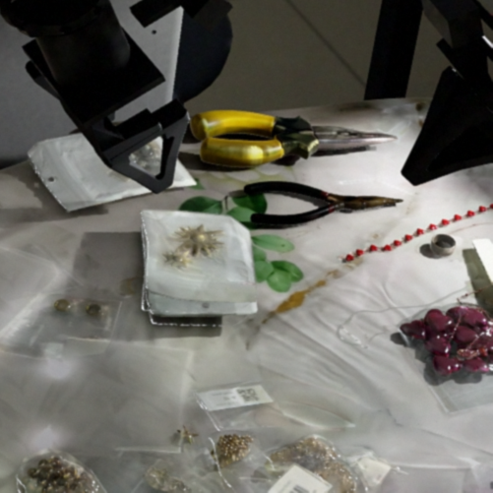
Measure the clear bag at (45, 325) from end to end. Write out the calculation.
Real size ≈ 7.3 cm
Edge pixels: (4, 321), (113, 334)
Size in pixels = √((113 - 4)² + (334 - 321)²) = 110 px
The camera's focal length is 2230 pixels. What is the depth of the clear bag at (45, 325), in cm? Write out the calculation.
Depth = focal length × real size / size in pixels = 2230 × 7.3 / 110 = 148.0 cm
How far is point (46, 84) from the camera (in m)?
1.609
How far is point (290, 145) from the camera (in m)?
1.657
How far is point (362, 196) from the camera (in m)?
1.629
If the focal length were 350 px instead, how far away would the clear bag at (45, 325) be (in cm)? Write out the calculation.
Depth = focal length × real size / size in pixels = 350 × 7.3 / 110 = 23.2 cm
